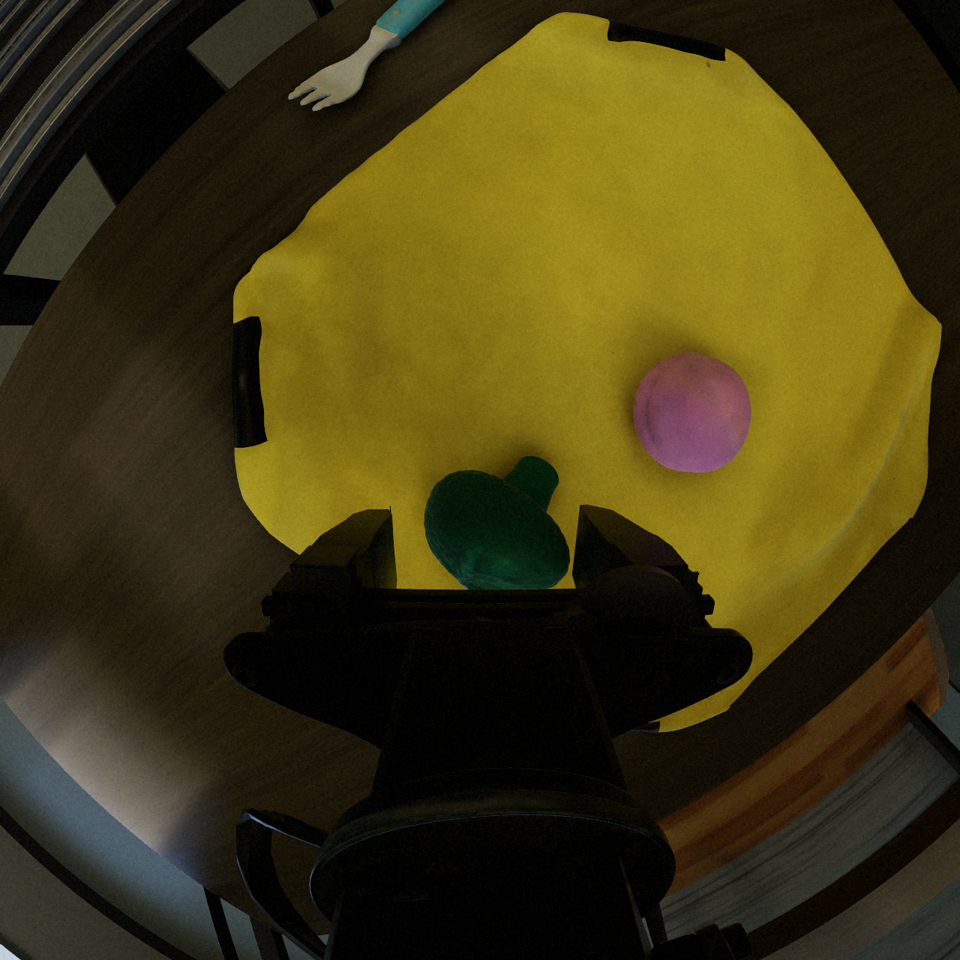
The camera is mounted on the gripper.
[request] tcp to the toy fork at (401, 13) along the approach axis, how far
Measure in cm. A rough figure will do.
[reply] 3
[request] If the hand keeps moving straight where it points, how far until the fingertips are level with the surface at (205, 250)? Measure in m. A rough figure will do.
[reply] 0.04
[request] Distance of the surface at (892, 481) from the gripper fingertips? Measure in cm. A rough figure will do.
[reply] 20
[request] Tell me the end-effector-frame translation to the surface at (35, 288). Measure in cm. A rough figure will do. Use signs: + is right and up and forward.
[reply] (-33, 14, 12)
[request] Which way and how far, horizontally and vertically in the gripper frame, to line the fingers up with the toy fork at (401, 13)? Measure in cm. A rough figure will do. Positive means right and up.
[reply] (-3, 20)
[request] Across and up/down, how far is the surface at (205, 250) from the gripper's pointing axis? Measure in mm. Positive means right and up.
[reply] (-115, 107)
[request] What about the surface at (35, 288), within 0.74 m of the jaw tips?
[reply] yes
